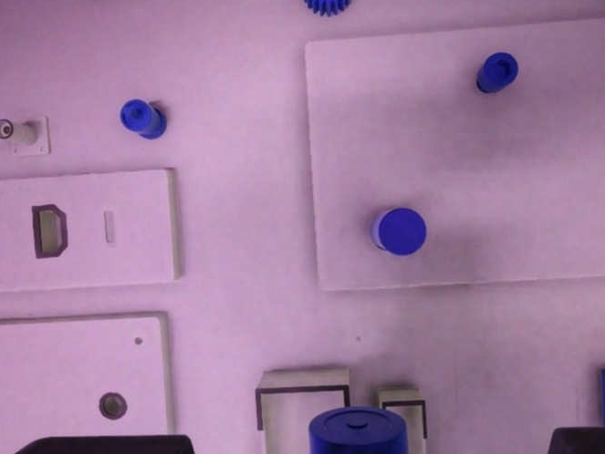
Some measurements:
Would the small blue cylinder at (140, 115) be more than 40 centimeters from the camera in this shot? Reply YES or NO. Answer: NO
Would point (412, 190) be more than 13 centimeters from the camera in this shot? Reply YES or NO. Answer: YES
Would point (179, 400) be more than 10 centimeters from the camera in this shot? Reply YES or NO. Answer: YES
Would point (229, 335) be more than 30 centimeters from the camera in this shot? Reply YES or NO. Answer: NO
